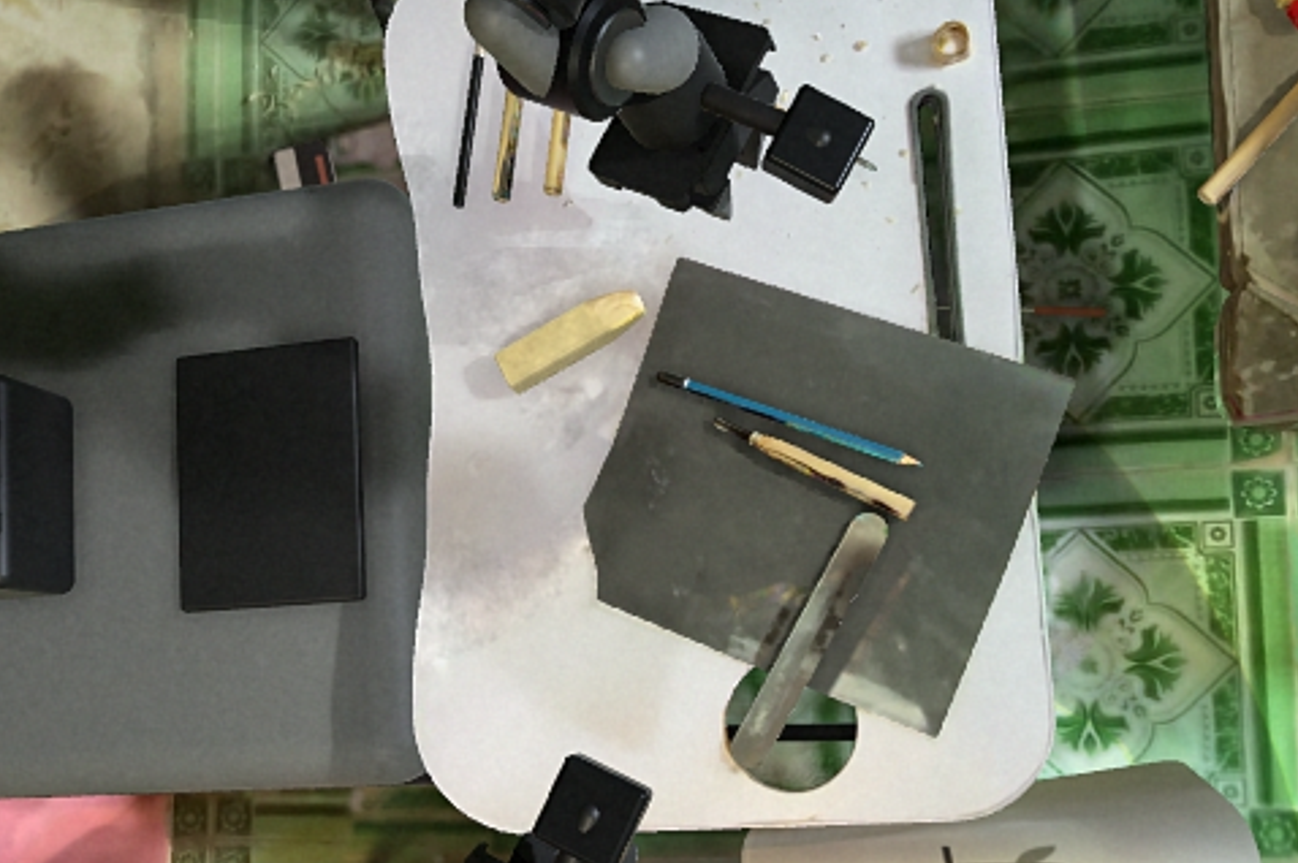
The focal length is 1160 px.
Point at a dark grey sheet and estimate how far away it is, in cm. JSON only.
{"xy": [658, 495], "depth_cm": 75.9}
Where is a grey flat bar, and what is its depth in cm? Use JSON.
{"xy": [758, 723], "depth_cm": 73.0}
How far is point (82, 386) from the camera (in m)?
0.924
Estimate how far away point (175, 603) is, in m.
0.893
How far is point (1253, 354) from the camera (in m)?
0.687
